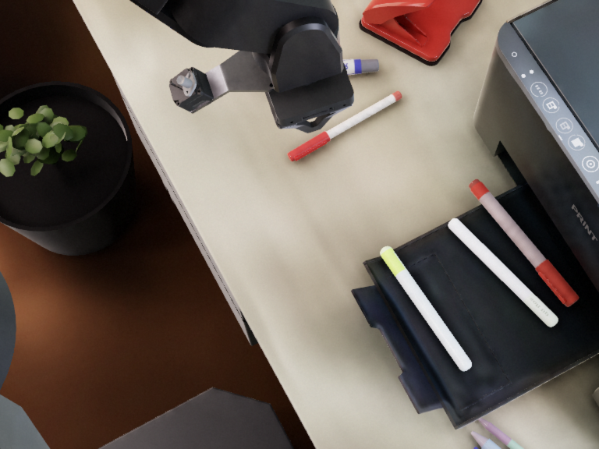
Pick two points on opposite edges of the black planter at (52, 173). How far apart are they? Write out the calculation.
Real size ≈ 27.2 cm
Endpoints: (18, 233), (100, 93)
Size in pixels = sqrt((100 - 18)^2 + (233 - 93)^2) = 162 px
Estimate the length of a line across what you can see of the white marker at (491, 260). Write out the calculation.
Real size ≈ 9.9 cm
Endpoints: (450, 220), (527, 296)
Size in pixels = sqrt((527 - 450)^2 + (296 - 220)^2) = 108 px
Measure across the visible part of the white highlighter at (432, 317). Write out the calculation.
Real size ≈ 10.5 cm
Endpoints: (400, 272), (468, 369)
Size in pixels = sqrt((468 - 400)^2 + (369 - 272)^2) = 118 px
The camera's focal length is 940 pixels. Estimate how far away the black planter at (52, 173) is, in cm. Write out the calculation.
Depth = focal length * real size / size in pixels = 940 * 27.2 / 162 = 157.8 cm
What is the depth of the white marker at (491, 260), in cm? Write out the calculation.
Depth = focal length * real size / size in pixels = 940 * 9.9 / 108 = 86.2 cm
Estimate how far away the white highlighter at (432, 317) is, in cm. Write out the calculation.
Depth = focal length * real size / size in pixels = 940 * 10.5 / 118 = 83.6 cm
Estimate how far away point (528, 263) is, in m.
0.87
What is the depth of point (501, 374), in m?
0.83
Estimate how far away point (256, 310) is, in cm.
87.6
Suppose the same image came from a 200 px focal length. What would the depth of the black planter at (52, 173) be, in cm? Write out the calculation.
Depth = focal length * real size / size in pixels = 200 * 27.2 / 162 = 33.6 cm
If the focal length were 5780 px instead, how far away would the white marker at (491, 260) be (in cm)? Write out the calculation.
Depth = focal length * real size / size in pixels = 5780 * 9.9 / 108 = 529.8 cm
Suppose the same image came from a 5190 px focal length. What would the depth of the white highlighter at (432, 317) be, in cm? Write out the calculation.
Depth = focal length * real size / size in pixels = 5190 * 10.5 / 118 = 461.8 cm
